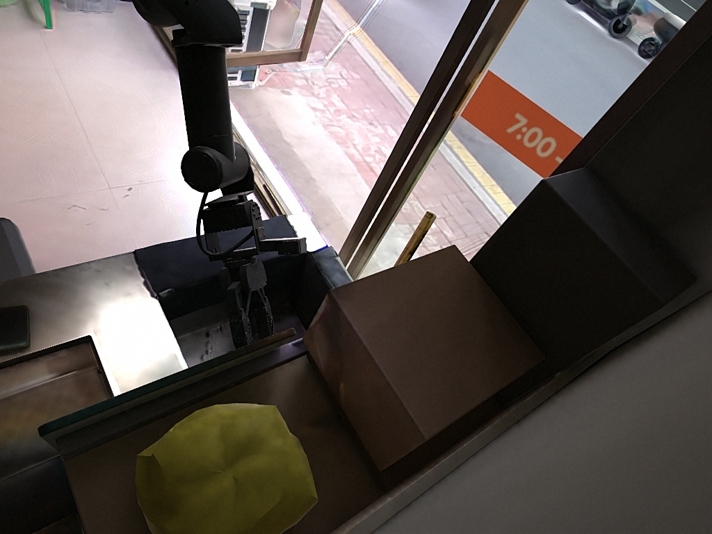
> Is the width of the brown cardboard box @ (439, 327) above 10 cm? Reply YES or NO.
YES.
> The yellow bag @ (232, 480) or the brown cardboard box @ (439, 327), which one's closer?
The yellow bag.
